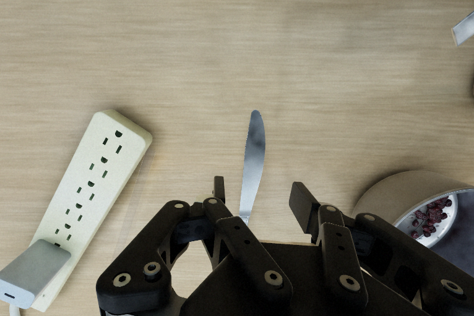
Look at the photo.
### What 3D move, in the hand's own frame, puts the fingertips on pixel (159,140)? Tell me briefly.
You'd move 89 mm left, 28 mm up and 47 mm forward.

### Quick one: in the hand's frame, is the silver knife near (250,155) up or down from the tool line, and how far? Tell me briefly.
Shift 13 mm up.

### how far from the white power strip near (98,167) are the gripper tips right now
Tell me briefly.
144 mm, roughly.

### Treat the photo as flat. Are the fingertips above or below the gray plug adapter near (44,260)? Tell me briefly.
The fingertips appear above the gray plug adapter near (44,260) in the photo.

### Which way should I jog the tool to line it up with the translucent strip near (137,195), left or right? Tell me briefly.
It's left for the translucent strip near (137,195).

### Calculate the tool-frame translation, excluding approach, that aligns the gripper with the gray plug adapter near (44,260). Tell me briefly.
Just 201 mm left and 83 mm down.

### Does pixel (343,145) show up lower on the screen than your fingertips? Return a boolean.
False.

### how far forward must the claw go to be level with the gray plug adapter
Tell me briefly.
7 mm in the pointing direction.

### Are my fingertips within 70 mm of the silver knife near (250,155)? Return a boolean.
True

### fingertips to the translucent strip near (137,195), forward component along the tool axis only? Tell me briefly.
Estimated 41 mm.

